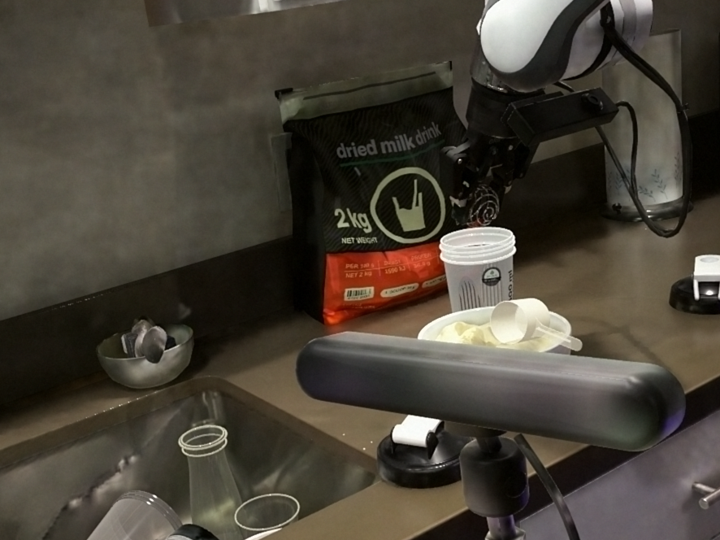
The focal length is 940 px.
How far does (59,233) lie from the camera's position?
47.94 inches

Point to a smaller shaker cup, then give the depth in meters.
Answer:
(487, 285), 1.144 meters

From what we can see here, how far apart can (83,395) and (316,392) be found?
822 millimetres

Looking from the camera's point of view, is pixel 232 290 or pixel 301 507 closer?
pixel 301 507

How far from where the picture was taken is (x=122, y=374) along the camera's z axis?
45.48 inches

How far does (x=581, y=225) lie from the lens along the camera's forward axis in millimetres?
1658

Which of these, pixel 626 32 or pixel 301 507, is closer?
pixel 626 32

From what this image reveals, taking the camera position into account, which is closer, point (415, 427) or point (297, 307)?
point (415, 427)

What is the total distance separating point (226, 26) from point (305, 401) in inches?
21.87

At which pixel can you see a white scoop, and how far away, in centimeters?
(522, 320), 104.1 centimeters

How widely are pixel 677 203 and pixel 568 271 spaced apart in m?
0.351

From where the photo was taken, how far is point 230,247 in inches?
54.03

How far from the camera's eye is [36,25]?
45.71 inches

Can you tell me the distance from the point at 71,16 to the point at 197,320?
0.440 m

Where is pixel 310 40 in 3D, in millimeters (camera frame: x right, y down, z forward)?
(-73, -338, 1399)

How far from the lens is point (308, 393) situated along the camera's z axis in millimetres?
444

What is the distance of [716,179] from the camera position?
1853 mm

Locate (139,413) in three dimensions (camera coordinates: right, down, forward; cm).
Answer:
(-27.6, 17.9, 115.7)

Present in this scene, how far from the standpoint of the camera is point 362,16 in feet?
4.747
